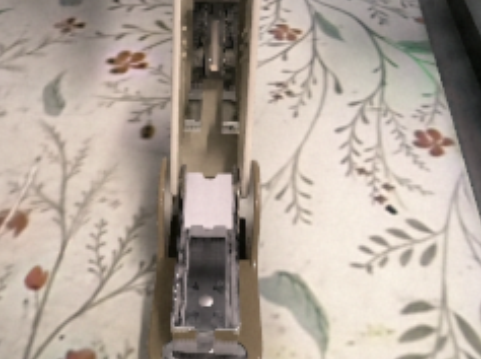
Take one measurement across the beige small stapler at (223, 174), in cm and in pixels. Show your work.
True size ≈ 2.6 cm
Edge pixels: (158, 174), (259, 174)
Size in the image = 259 - 158 = 101 px
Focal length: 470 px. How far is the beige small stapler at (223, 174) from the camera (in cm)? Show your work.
Depth = focal length · true size / size in the image = 470 · 2.6 / 101 = 12.1 cm
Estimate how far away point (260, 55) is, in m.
0.21
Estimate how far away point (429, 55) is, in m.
0.21
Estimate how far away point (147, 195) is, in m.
0.16
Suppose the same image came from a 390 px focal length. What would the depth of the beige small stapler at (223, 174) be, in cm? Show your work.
Depth = focal length · true size / size in the image = 390 · 2.6 / 101 = 10.0 cm
